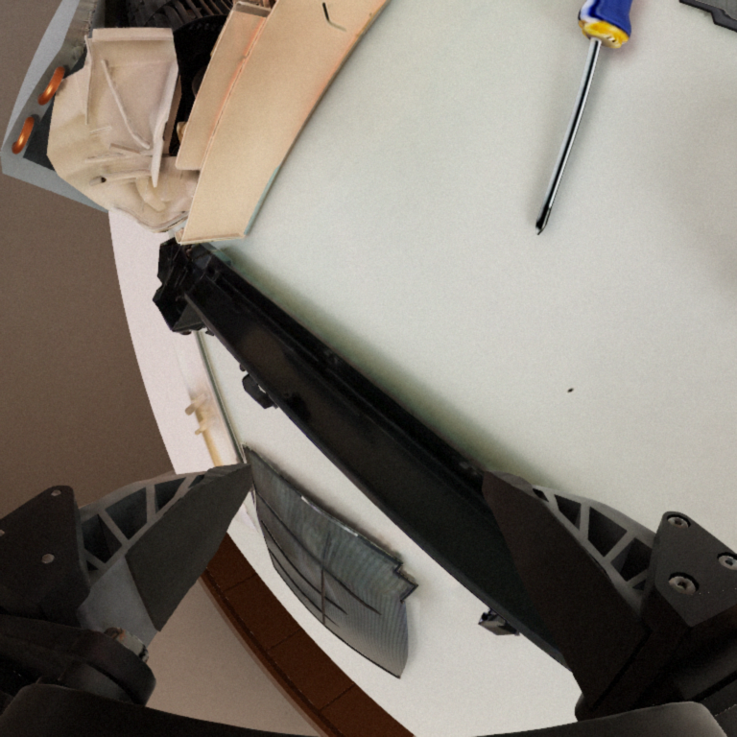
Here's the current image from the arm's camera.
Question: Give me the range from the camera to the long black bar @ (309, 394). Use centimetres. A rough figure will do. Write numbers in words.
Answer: Twenty-six centimetres.

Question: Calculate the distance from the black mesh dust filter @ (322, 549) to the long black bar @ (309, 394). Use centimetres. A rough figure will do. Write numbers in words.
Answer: Twenty centimetres.

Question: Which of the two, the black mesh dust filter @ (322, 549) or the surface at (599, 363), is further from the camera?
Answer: The black mesh dust filter @ (322, 549).

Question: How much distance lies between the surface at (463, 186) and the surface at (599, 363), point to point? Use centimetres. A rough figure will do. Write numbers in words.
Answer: Eleven centimetres.

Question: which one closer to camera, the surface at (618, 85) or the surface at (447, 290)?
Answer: The surface at (618, 85).

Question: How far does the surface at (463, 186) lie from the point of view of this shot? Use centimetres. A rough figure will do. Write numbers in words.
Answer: Seventeen centimetres.

